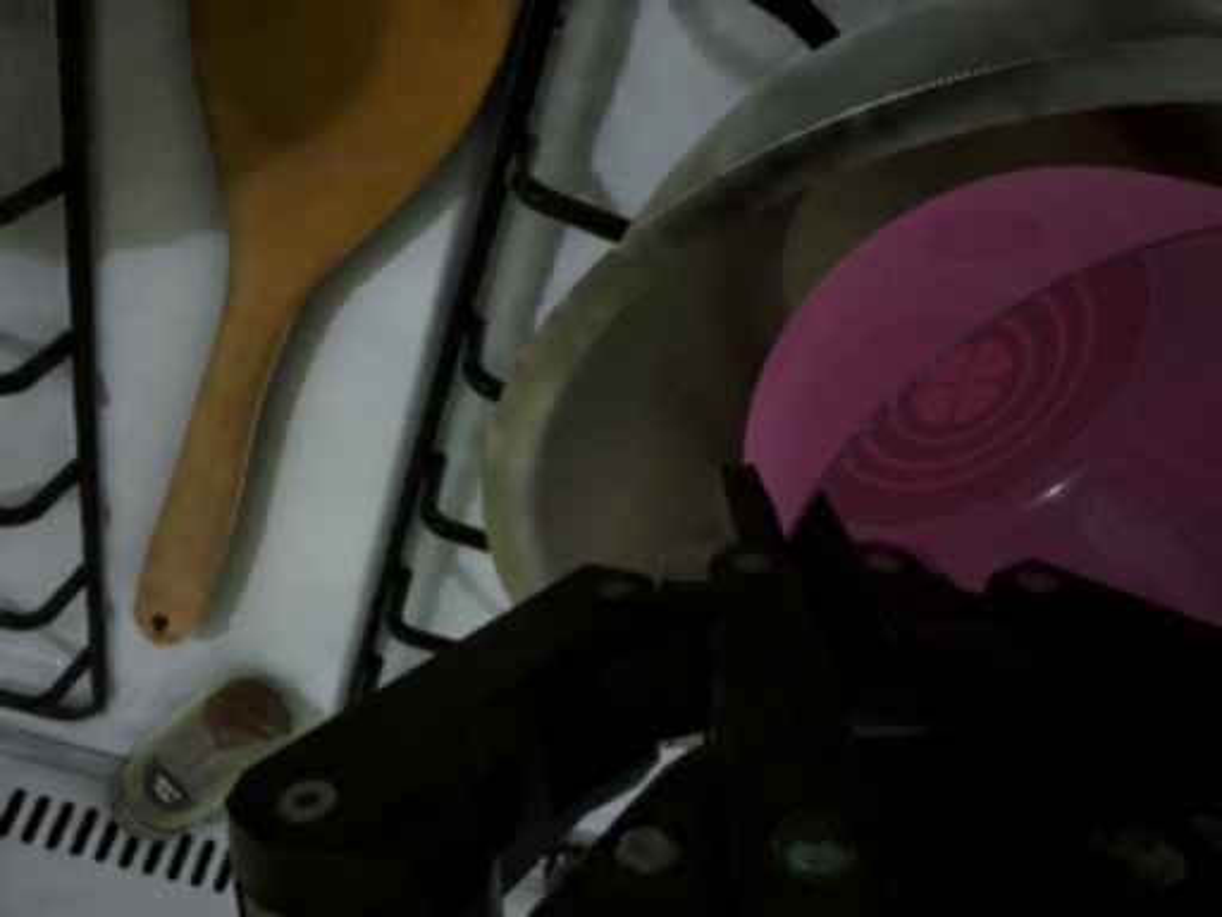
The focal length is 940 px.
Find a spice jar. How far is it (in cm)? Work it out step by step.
Pixel: (192, 762)
Edge pixels: (136, 812), (284, 685)
Size in pixels = √((284 - 136)² + (812 - 685)²) = 195 px
Real size ≈ 8.4 cm
Distance = focal length · real size / size in pixels = 940 · 8.4 / 195 = 40.5 cm
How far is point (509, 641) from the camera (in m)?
0.109
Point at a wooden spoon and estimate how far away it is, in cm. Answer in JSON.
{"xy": [387, 79], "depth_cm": 22.2}
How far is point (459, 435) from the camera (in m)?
0.322
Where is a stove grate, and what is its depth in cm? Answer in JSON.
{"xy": [68, 56], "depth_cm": 23.1}
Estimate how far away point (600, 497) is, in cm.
20.1
